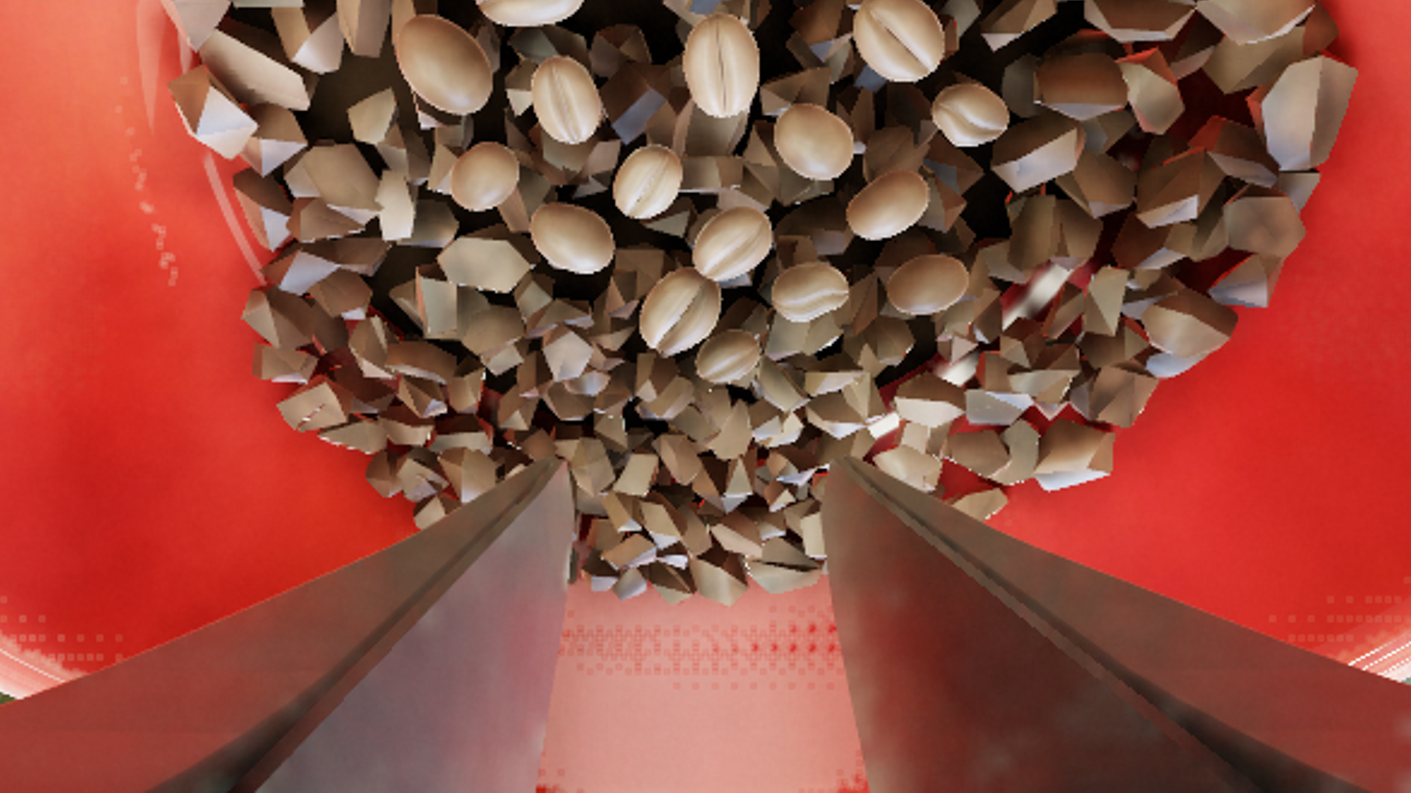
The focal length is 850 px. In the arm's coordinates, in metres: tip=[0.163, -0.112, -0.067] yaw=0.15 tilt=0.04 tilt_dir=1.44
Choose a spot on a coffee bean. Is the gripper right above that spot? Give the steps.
Coffee bean: pixel (724, 234)
Spot straight below the gripper: (692, 343)
Offset right in the image ≈ 0.003 m
Offset up in the image ≈ 0.027 m
Image right, in the arm's axes = (cos(yaw), sin(yaw)) = (cos(0.15), sin(0.15)) = (0.989, 0.149)
Image up, in the arm's axes = (-sin(yaw), cos(yaw)) = (-0.149, 0.989)
Move = offset right × image right + offset up × image up = 0.003 × (0.989, 0.149) + 0.027 × (-0.149, 0.989) = (-0.001, 0.027) m
Goal = tip + move = (0.163, -0.112) + (-0.001, 0.027) = (0.162, -0.085) m
Length of the move = √((-0.001)² + 0.027²) = 0.027 m
Lined up (within 0.02 m)? 0.027 ≥ 0.02, so no
